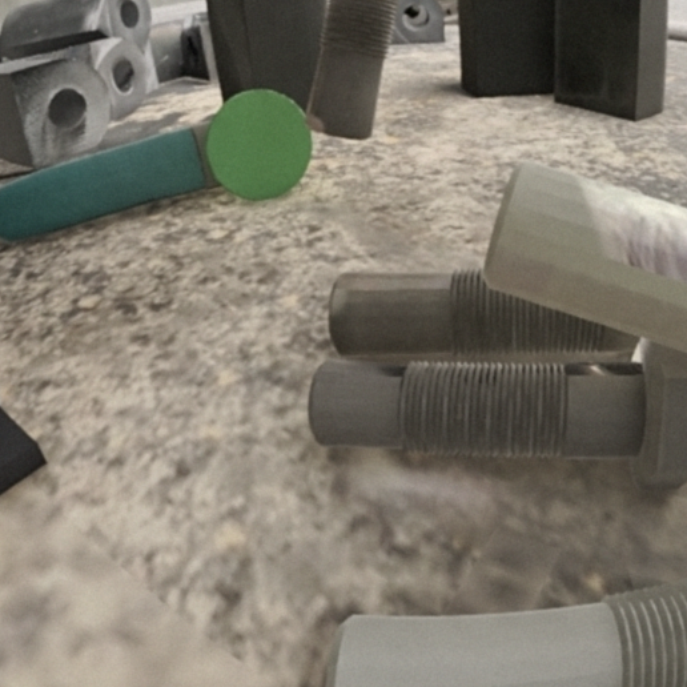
Q1. Tell me the distance from the camera to the teal angle grinder @ <274, 157>. (Unit: centimetres)
A1. approximately 50.0 cm

Q2. Which of the dark grey block @ <631, 11> and the smaller steel bolt @ <345, 68> is at the front, depth-wise?
A2. the smaller steel bolt

Q3. Of point <344, 661> and point <499, 242>, which sits deeper in the scene?
A3. point <499, 242>

Q4. Can you tell me whether point <32, 107> or point <414, 334> is closer to the camera?
A4. point <414, 334>

Q5. Compared with point <405, 392>, is point <424, 0> closer to the camera? (Y/N)
A5. N

Q6. How far does point <83, 68> lie from the point of view of this shot in centimetres?
A6. approximately 67.4 cm

